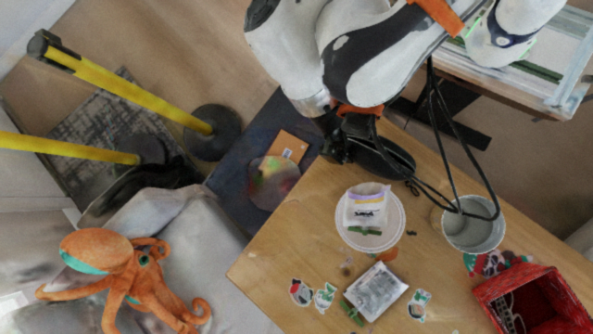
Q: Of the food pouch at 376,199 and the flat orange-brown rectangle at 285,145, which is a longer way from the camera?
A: flat orange-brown rectangle
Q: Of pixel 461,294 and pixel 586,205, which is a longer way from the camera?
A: pixel 586,205
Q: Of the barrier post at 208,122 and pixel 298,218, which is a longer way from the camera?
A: barrier post at 208,122
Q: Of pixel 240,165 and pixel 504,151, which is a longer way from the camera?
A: pixel 504,151
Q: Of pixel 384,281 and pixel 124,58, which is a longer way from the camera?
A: pixel 124,58
